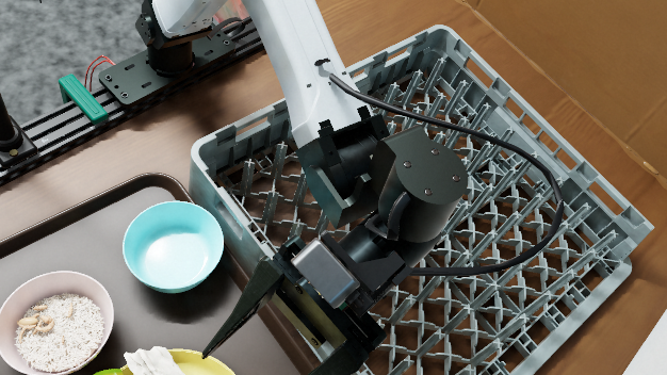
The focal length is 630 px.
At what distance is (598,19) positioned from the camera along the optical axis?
3.353 ft

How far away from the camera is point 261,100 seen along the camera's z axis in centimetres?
99.8

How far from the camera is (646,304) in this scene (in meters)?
0.95

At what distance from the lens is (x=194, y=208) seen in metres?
0.83

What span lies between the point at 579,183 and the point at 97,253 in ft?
2.29

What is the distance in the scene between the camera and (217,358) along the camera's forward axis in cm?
78.3

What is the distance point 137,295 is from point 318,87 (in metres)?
0.41

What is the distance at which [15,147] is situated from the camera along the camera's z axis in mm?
835

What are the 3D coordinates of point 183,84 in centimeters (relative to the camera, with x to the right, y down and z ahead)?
(-22.6, -15.7, 96.3)

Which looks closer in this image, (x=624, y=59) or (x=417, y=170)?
(x=417, y=170)

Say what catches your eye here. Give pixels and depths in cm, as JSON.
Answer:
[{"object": "blue bowl", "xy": [164, 232], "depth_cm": 84.6}, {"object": "grey dishwasher rack", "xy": [498, 121], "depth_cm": 102.2}, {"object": "leftover rice", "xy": [50, 345], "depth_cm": 74.2}, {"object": "pale pink bowl", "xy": [51, 280], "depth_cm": 75.7}]

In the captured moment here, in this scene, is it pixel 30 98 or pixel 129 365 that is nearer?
pixel 129 365

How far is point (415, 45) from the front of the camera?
101.9cm

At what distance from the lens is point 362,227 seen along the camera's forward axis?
50.9 centimetres

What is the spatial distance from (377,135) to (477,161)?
1.476 ft

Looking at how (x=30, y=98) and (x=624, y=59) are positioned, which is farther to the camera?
(x=30, y=98)

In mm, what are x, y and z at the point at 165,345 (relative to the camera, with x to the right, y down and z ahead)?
(-200, 188, 779)

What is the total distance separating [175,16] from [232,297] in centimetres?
35.8
